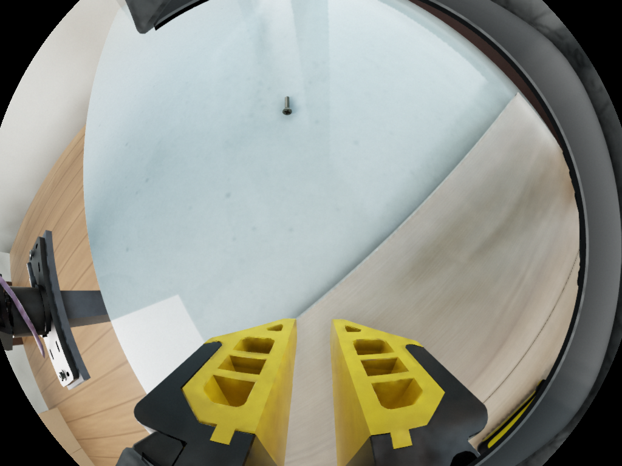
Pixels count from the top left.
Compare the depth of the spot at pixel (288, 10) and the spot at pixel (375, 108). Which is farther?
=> the spot at pixel (288, 10)
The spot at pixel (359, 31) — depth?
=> 0.187 m
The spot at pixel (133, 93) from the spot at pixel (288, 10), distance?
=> 0.241 m
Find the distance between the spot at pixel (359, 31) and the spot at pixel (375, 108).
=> 0.136 m
